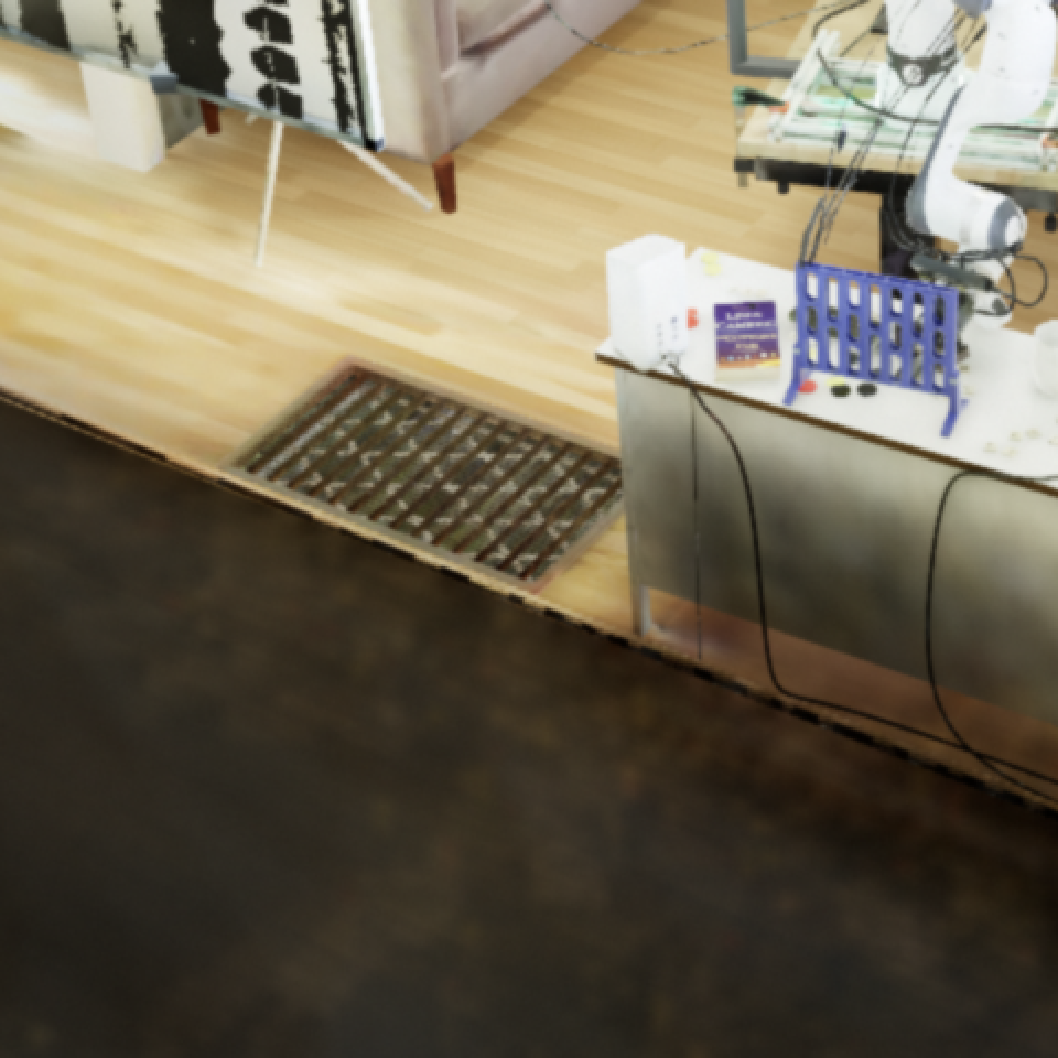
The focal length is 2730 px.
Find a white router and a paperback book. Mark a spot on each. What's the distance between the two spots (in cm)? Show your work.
White router: at (635, 305), depth ≈ 445.6 cm
Paperback book: at (754, 353), depth ≈ 449.4 cm
Difference in the image plane ≈ 21.4 cm
Depth difference = 449.4 - 445.6 = 3.8 cm
Distance = √(difference in the image plane² + depth difference²) = √(21.4² + 3.8²) = 21.7 cm
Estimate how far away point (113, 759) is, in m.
4.868
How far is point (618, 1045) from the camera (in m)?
4.221
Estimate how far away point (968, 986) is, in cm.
423.3
